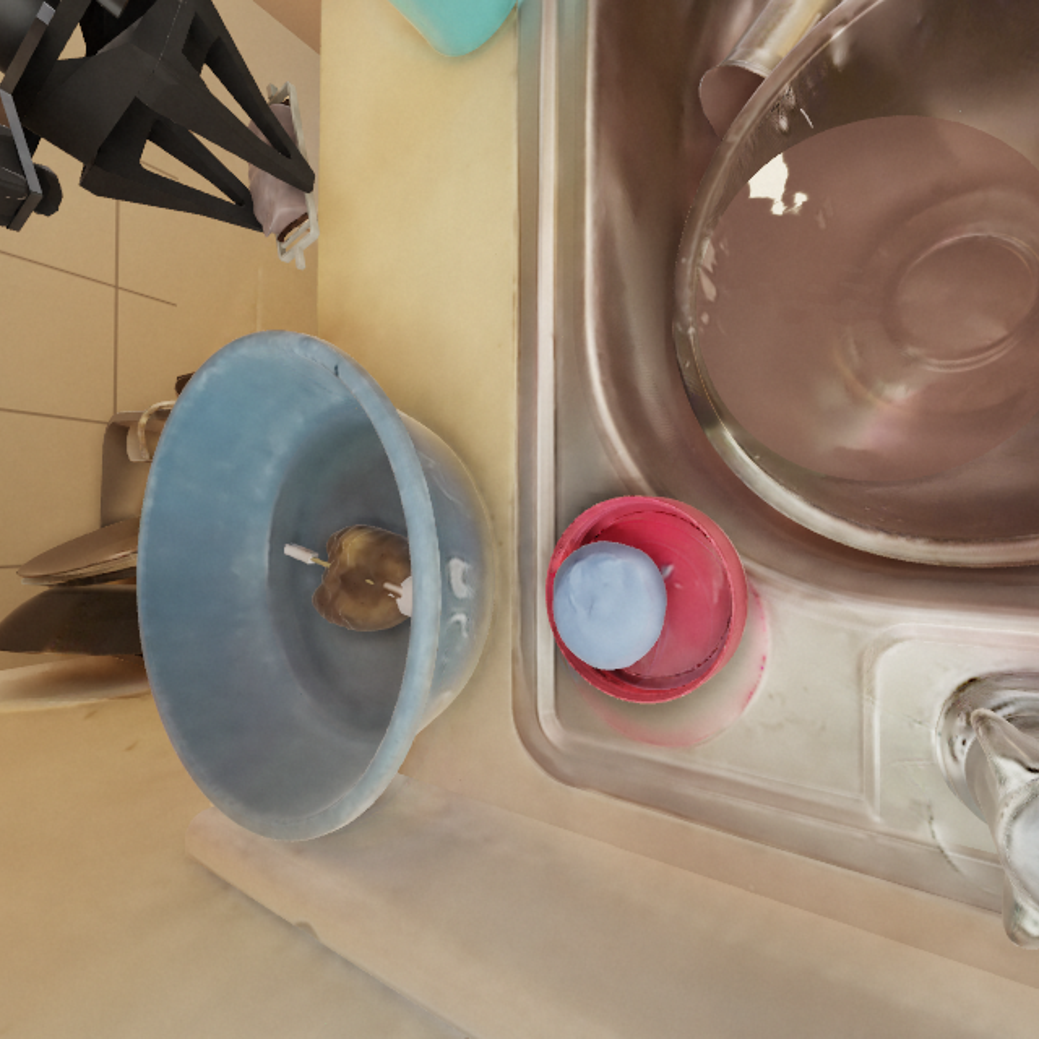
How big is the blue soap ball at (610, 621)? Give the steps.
True size ≈ 5.4 cm
Edge pixels: (610, 542), (610, 668)
Apparent size = 668 - 542 = 126 px
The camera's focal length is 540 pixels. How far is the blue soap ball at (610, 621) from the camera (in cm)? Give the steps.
Distance from the camera = focal length × true size / apparent size = 540 × 5.4 / 126 = 23.1 cm
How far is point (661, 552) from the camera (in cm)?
24.1
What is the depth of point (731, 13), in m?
0.345
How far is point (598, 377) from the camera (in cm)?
26.3
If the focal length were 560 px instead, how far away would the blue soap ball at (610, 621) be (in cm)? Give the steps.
Distance from the camera = focal length × true size / apparent size = 560 × 5.4 / 126 = 24.0 cm
